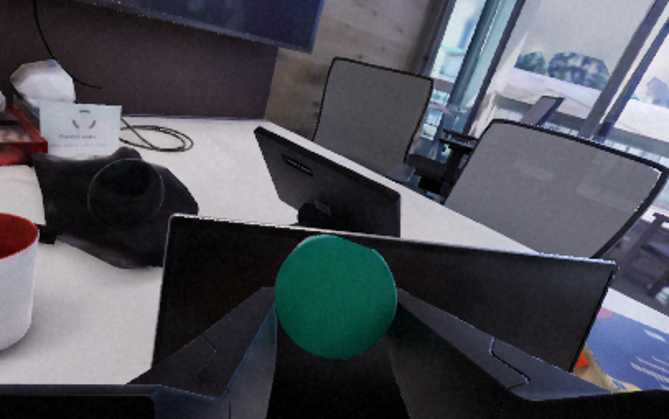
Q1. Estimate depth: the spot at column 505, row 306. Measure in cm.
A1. approx. 29.9 cm

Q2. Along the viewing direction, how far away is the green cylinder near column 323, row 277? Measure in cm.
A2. approx. 9.1 cm

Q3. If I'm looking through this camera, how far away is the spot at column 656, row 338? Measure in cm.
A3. approx. 65.9 cm

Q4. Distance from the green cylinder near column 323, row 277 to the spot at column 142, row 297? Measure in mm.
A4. approx. 432 mm

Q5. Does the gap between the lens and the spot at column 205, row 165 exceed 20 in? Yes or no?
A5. yes

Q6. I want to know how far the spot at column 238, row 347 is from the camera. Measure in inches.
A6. approx. 2.5 in

